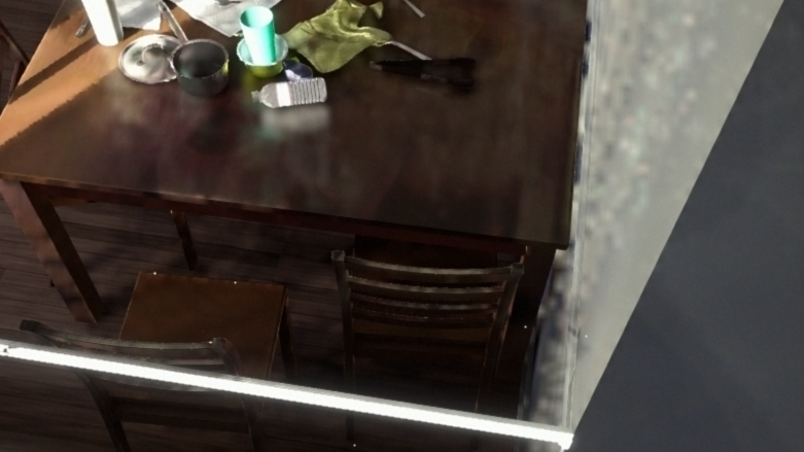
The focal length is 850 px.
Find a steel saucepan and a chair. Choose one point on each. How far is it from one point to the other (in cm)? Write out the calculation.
Steel saucepan: at (188, 65), depth: about 234.5 cm
Chair: at (380, 310), depth: about 233.6 cm
Difference across the image: about 85.5 cm
Depth difference = 234.5 - 233.6 = 0.9 cm
Total distance = sqrt(difference across the image^2 + depth difference^2) = sqrt(85.5^2 + 0.9^2) = 85.5 cm
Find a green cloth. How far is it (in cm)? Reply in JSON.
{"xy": [331, 39], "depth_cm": 236.8}
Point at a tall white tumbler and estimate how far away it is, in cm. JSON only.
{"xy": [104, 25], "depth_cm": 233.1}
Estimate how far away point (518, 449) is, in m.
2.500
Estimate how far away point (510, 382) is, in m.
2.770
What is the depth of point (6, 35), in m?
2.474
